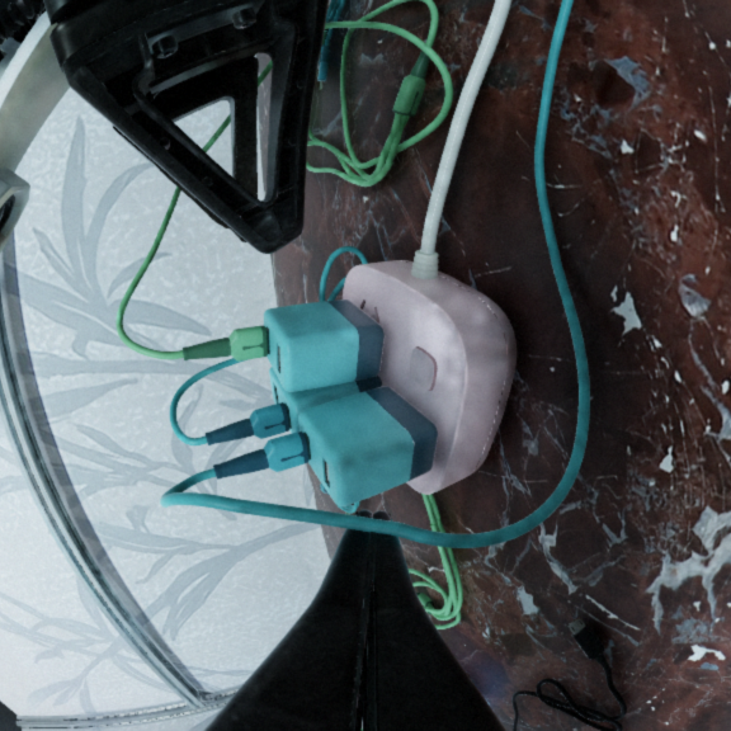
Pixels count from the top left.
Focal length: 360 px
Project the fingertip-to-larger teal plug @ (375, 433) vector onto the approach axis: how long is it? In centimeters, please.
4.6
The smaller teal plug @ (343, 355): lateral and vertical shift needed to align the TCP? In centimeters, please.
1.5 to the left, then 1.5 up
How far is the white power strip cord @ (444, 177) from where the fingertips are? In centimeters, please.
12.6
What depth would a depth sensor at the camera report for the green cable @ (404, 107)? In centimeters, please.
14.0
Relative to the gripper's current aim, how far over and up or down is the green cable @ (404, 107)? In centimeters, please.
1.0 to the right, then 12.3 up
